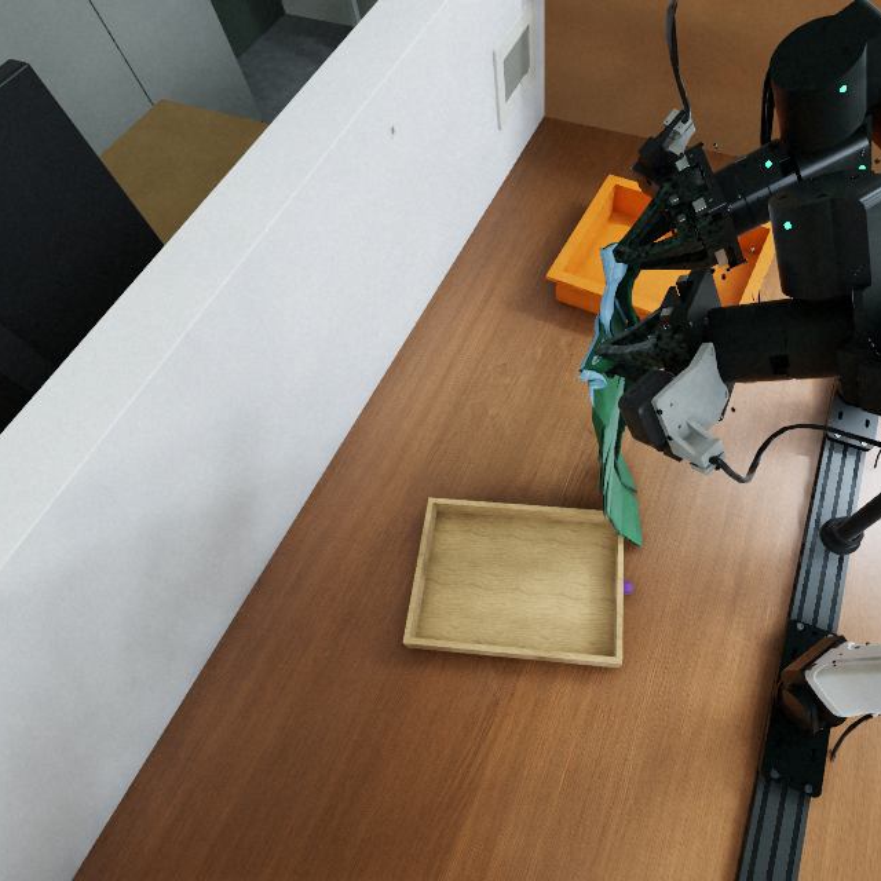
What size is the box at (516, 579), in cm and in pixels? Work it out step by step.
Physical size ≈ 30.7 cm
Endpoints: (415, 570), (631, 591)
Size in pixels = √((631 − 415)² + (591 − 570)²) = 217 px
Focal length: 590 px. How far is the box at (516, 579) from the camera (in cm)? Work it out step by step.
Depth = focal length × physical size / size in pixels = 590 × 30.7 / 217 = 83.5 cm
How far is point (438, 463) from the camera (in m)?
0.960
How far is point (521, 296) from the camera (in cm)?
111.9
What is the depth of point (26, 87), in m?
0.746
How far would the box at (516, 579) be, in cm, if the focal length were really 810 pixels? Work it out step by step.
Depth = focal length × physical size / size in pixels = 810 × 30.7 / 217 = 114.6 cm
